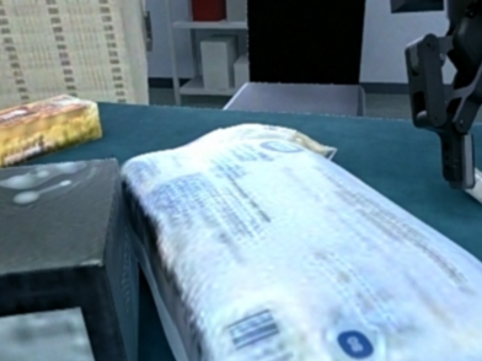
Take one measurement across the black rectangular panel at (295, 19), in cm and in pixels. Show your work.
Actual size ~ 39.2 cm
Edge pixels: (247, 17), (363, 24)
Apparent size = sqrt((363 - 247)**2 + (24 - 17)**2) = 116 px
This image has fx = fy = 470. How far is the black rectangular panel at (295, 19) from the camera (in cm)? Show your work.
Distance from the camera = focal length * actual size / apparent size = 470 * 39.2 / 116 = 158.8 cm
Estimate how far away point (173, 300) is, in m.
0.174
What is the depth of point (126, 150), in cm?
48.8
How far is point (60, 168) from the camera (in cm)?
25.1
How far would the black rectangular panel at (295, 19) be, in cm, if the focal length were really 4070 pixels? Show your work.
Distance from the camera = focal length * actual size / apparent size = 4070 * 39.2 / 116 = 1375.4 cm
